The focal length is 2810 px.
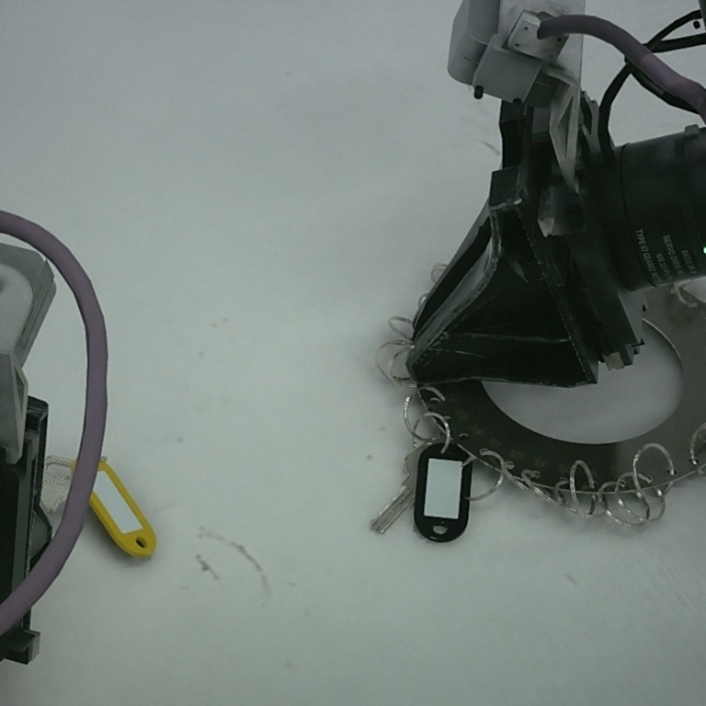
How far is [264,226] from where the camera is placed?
4.087 ft

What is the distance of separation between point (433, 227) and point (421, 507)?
173 mm

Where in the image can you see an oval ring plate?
[506, 439]

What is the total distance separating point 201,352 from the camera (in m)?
1.189

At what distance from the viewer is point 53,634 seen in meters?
1.079

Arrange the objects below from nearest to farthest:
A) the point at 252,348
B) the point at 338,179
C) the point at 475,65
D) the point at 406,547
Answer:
the point at 475,65
the point at 406,547
the point at 252,348
the point at 338,179

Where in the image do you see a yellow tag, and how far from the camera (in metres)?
[118,517], 1.104 metres

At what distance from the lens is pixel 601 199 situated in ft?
3.519

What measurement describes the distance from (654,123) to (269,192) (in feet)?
0.596

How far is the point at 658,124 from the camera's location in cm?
129.2

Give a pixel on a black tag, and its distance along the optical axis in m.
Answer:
(443, 505), 1.118 m

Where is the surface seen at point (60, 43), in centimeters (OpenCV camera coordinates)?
(-14.0, -14.8, 134.2)

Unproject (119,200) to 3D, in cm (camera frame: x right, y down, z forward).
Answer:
(-10.4, -6.8, 125.9)

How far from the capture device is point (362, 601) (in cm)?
108.9

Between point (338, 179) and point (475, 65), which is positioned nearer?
point (475, 65)

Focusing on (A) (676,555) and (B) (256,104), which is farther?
(B) (256,104)

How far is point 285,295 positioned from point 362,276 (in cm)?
3.5

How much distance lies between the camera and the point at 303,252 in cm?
123.3

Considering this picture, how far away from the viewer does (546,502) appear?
1.125m

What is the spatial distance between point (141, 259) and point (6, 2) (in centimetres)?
20.1
